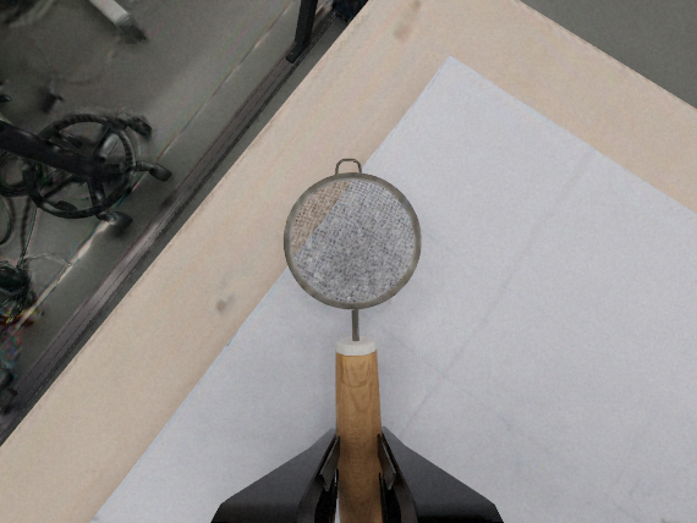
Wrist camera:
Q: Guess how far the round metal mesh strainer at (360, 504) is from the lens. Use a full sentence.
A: Seen from the camera, the round metal mesh strainer at (360, 504) lies at a depth of 112 millimetres.
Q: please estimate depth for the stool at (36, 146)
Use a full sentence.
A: The stool at (36, 146) is at a depth of 628 millimetres.
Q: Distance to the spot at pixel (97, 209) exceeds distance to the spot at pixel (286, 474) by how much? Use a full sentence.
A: The depth of the spot at pixel (97, 209) exceeds that of the spot at pixel (286, 474) by 643 millimetres.
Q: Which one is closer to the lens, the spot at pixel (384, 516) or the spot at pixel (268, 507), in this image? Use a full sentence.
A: Measured from the camera, the closer of the spot at pixel (384, 516) and the spot at pixel (268, 507) is the spot at pixel (268, 507).
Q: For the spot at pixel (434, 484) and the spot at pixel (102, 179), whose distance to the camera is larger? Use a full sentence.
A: Seen from the camera, of the spot at pixel (434, 484) and the spot at pixel (102, 179) the further one is the spot at pixel (102, 179).
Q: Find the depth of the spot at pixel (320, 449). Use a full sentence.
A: From where the picture was taken, the spot at pixel (320, 449) is about 100 millimetres away.
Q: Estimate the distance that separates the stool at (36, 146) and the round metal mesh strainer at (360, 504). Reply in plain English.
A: Straight-line distance, the stool at (36, 146) to the round metal mesh strainer at (360, 504): 1026 millimetres.
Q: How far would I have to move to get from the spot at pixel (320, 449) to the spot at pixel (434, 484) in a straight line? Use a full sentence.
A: A string stretched from the spot at pixel (320, 449) to the spot at pixel (434, 484) would measure 48 millimetres.
